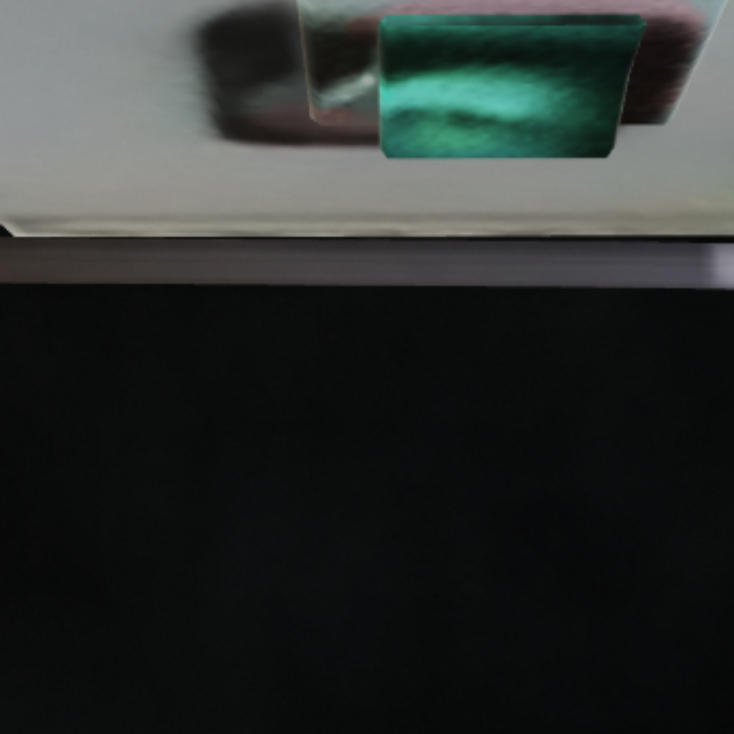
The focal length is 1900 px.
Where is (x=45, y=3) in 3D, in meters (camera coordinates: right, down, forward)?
(-0.022, -0.025, 0.131)

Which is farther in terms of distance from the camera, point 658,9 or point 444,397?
point 444,397

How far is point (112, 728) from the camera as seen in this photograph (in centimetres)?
98.6

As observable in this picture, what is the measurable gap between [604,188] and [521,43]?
4.9cm

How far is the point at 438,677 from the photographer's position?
983 mm

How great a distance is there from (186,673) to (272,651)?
0.147ft

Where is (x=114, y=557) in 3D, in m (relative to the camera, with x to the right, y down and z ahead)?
(-0.129, 0.097, 0.978)

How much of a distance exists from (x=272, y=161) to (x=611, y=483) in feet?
2.692

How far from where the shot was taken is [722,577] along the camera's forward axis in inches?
38.47

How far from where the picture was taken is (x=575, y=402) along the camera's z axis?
97.0 centimetres

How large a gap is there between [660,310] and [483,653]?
196 mm

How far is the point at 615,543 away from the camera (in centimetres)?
97.6

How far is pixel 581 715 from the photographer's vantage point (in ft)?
3.228

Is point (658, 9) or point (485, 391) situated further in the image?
point (485, 391)

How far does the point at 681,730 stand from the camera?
984 mm

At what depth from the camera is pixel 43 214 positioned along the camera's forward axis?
0.184 m

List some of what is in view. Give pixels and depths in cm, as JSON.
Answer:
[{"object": "power switch", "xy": [440, 75], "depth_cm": 13.4}]
